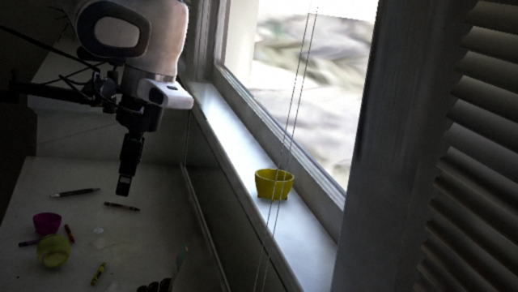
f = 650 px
> Could you tell me whether the tennis ball would fit into a gap 10 cm wide?
Yes.
> The tennis ball or the pen: which one is farther away from the camera? Use a full sentence.
Checking the tennis ball against the pen, the farther from the camera turns out to be the pen.
